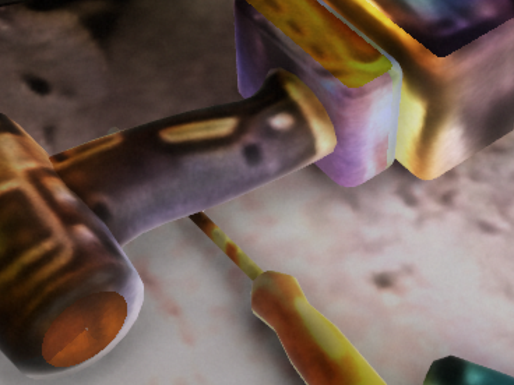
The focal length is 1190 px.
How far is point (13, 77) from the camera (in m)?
0.549
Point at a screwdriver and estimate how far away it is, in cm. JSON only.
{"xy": [331, 370], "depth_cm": 41.8}
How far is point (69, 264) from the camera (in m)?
0.405
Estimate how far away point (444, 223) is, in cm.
48.3
